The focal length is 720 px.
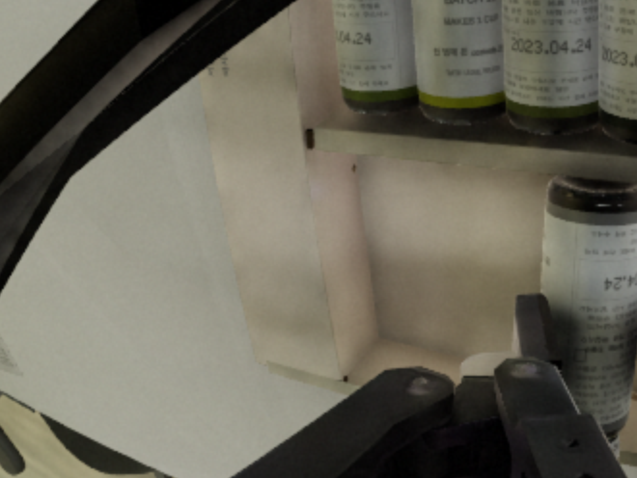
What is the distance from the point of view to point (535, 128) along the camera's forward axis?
0.509 ft

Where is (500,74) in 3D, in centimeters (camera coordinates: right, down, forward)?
(4.2, -3.9, 16.1)

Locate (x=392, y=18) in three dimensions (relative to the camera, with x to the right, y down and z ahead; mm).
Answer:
(17, -53, 167)

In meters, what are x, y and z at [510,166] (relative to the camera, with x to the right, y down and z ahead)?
(0.045, -0.017, 0.164)

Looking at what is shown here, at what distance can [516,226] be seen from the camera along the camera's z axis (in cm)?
19.8

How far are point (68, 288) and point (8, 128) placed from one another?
37.3 centimetres

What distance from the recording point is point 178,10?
1.9 centimetres

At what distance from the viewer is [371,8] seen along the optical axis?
16.6 centimetres

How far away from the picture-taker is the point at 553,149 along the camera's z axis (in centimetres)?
15.6

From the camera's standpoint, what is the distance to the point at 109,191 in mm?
309

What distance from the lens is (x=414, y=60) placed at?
0.569 ft

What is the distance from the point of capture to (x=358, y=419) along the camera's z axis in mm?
109

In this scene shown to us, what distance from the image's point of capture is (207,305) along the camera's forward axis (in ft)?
0.991
